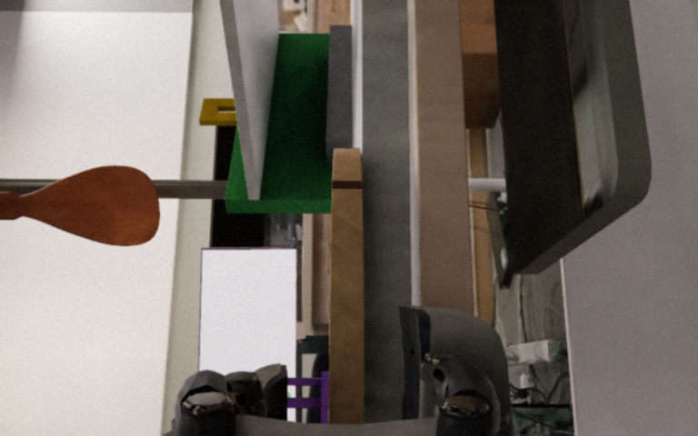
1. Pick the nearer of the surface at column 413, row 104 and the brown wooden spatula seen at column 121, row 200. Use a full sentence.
Between the surface at column 413, row 104 and the brown wooden spatula seen at column 121, row 200, the lens is nearest to the surface at column 413, row 104.
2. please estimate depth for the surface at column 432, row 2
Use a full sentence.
Seen from the camera, the surface at column 432, row 2 lies at a depth of 25 centimeters.
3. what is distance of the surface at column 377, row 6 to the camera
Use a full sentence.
The camera depth at the surface at column 377, row 6 is 26 centimeters.
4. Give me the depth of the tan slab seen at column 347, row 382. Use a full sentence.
The tan slab seen at column 347, row 382 lies at roughly 19 centimeters from the camera.
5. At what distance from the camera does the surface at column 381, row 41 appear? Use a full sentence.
The range from the camera to the surface at column 381, row 41 is 26 centimeters.
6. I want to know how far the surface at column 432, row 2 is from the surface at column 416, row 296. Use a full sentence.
The 3D distance between the surface at column 432, row 2 and the surface at column 416, row 296 comes to 11 centimeters.
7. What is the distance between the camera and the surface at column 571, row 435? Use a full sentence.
The z-distance from the camera to the surface at column 571, row 435 is 180 centimeters.
